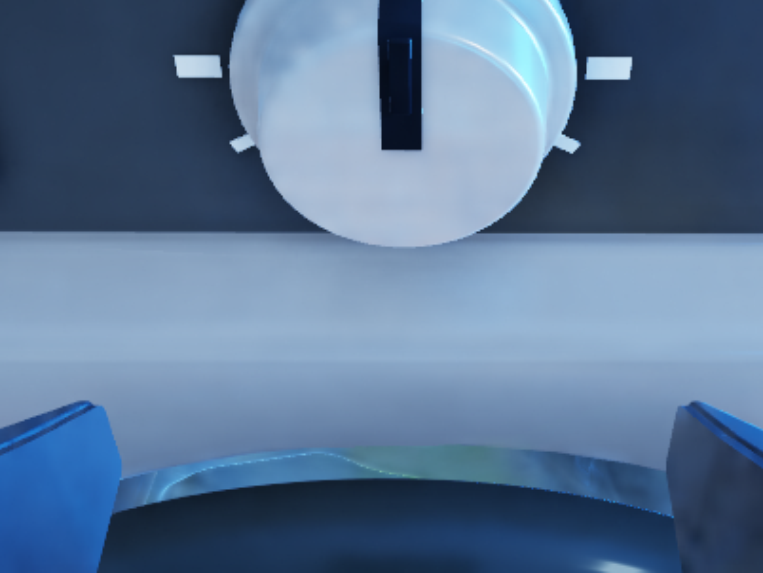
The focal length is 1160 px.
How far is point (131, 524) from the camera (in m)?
0.222
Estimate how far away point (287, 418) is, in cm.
20.6
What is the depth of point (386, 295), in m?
0.197
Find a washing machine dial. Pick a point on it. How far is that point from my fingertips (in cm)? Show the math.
Where the fingertips would meet: at (392, 432), depth ≈ 12.8 cm
Washing machine dial: at (348, 65), depth ≈ 14.8 cm
Ahead = object depth − fingertip depth = 14.8 − 12.8 = 2.0 cm
Right of the fingertips ≈ -0.7 cm
Down from the fingertips ≈ -4.3 cm
Total distance = √(ahead² + right² + down²) = √(2.0² + (-0.7)² + (-4.3)²) = 4.8 cm
